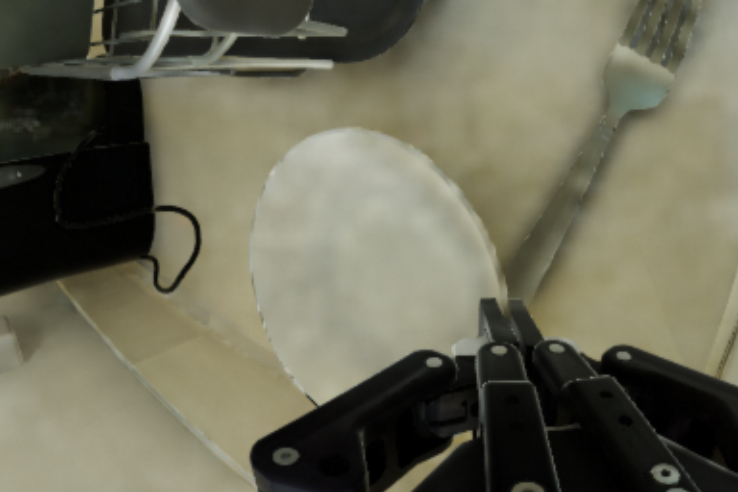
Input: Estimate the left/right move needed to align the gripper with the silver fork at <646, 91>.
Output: 6.5cm to the right
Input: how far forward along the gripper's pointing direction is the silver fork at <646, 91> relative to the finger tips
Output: 2.4cm
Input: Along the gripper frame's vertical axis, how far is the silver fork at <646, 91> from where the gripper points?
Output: 8.7cm up
